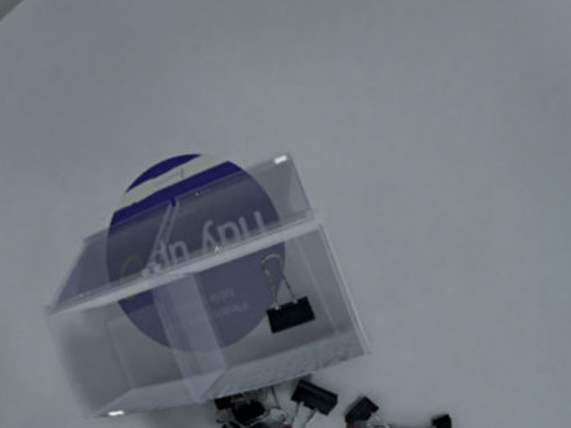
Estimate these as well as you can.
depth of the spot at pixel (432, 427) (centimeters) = 15.9
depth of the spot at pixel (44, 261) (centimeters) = 21.3
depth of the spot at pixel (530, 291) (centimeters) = 16.6
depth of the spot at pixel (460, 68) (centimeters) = 19.2
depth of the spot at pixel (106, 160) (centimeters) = 21.5
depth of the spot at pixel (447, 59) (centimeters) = 19.4
